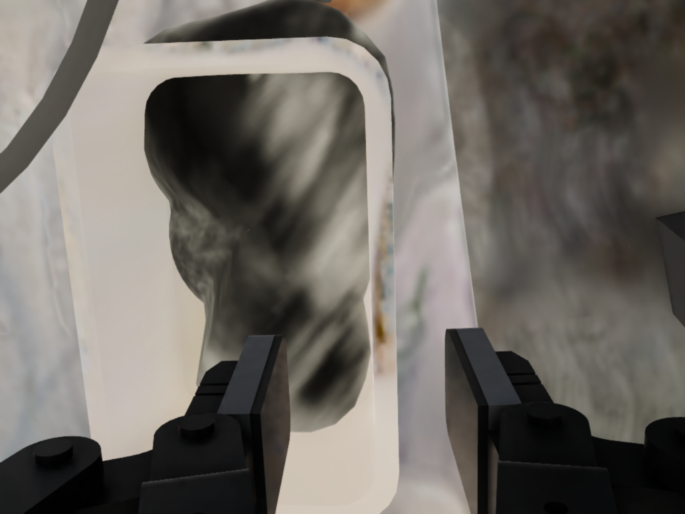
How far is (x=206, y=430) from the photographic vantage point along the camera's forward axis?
11.0 centimetres

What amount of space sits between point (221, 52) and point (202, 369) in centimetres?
10.3

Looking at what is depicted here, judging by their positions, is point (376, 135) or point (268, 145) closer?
point (376, 135)

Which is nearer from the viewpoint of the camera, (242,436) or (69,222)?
(242,436)

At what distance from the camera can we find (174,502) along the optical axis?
3.37 inches

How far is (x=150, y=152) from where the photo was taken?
0.792 feet

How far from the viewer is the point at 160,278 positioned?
257 mm

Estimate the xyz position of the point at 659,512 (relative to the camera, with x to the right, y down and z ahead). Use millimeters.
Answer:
(41, 33, 103)

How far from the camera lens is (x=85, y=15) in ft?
0.422

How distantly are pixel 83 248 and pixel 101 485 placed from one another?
0.115 metres

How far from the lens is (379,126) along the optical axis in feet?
0.638

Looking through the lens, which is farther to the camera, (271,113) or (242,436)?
(271,113)

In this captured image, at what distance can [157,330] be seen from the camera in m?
0.255

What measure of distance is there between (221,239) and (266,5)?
71 mm

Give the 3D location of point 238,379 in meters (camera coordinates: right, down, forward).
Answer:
(-0.017, 0.020, 0.132)

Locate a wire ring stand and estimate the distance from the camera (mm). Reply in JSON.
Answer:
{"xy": [74, 61], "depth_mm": 130}

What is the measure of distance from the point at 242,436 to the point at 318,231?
4.89 inches

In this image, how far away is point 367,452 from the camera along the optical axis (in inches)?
9.42
